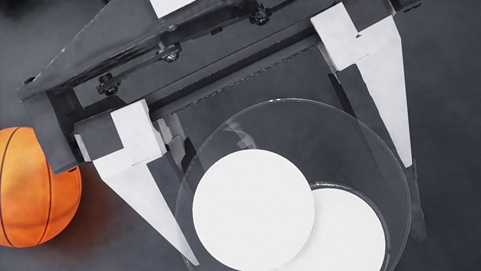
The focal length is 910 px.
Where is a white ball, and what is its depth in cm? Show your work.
Pixel: (235, 217)
Opposite edges: (193, 210), (314, 210)
Size in the image = 314 - 193 = 121 px
Actual size ≈ 3.8 cm
Depth = focal length * actual size / size in the image = 910 * 3.8 / 121 = 28.6 cm
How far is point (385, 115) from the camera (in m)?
0.325
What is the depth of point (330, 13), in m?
0.315
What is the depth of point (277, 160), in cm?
28.8
